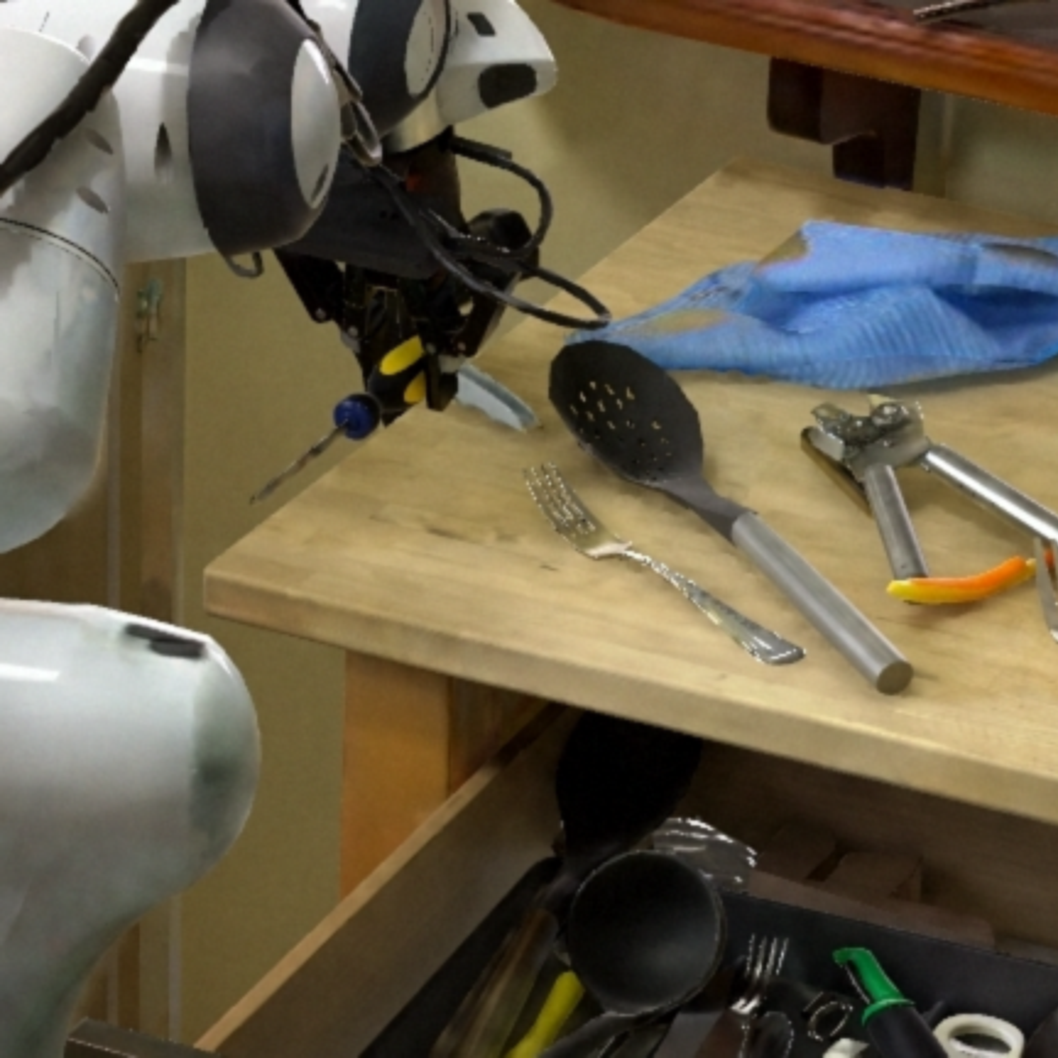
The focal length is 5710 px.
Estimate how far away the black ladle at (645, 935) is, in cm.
299.4
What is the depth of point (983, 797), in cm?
274.3
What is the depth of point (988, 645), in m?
2.85
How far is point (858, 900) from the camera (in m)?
2.91
